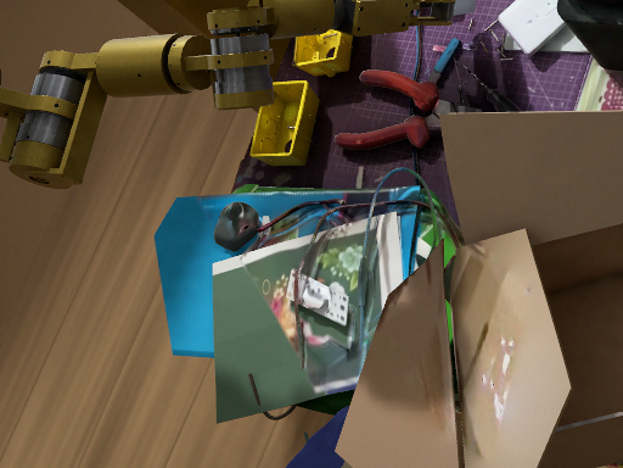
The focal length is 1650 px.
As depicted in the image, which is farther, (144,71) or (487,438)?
(144,71)

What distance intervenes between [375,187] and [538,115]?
0.391 metres

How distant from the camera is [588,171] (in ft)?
5.510

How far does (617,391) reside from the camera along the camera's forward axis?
5.823ft

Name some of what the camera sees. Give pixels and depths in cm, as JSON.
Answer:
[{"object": "yellow box", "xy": [269, 126], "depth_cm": 213.2}, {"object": "cables", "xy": [363, 297], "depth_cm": 189.9}, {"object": "white rectangular bracket", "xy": [340, 306], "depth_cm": 190.8}, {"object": "red handled pliers", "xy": [414, 133], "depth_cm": 200.9}]

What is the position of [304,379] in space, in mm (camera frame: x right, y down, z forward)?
(-8, 168, 1909)

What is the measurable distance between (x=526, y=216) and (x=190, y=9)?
0.890m

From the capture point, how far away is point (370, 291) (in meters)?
1.909

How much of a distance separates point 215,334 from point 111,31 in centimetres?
160.7

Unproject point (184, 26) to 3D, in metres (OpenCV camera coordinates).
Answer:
(-0.195, -0.317, 2.523)

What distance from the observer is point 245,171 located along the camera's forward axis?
215.8 cm

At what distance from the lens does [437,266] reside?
177.5cm

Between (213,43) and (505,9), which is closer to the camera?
(213,43)

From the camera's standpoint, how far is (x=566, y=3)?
72.68 inches

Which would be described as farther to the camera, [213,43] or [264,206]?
[264,206]

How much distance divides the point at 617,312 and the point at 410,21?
409 millimetres

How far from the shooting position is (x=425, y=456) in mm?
1658

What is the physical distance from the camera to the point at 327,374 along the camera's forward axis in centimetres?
189.3
